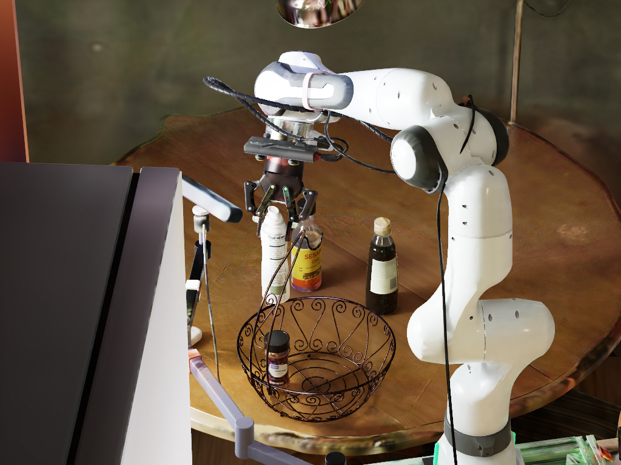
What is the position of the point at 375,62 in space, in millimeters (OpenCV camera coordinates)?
(149, -389, 5362)

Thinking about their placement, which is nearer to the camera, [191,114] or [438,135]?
[438,135]

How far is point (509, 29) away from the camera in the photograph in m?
5.289

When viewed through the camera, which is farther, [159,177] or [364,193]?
[364,193]

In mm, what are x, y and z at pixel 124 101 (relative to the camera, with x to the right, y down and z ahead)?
(-433, -306, 5468)

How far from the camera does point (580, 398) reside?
16.220 ft

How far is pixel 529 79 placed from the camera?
17.592ft

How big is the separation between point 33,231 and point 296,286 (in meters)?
1.567

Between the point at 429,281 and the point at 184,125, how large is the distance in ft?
2.577

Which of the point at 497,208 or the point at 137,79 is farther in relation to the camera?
the point at 137,79

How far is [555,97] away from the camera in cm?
538.7

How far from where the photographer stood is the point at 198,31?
17.528ft

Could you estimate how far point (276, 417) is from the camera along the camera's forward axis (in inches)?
175.72

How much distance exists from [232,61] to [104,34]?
30.0 centimetres

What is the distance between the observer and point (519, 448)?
14.346ft

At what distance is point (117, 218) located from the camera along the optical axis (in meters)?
3.278

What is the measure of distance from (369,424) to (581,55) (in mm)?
1263
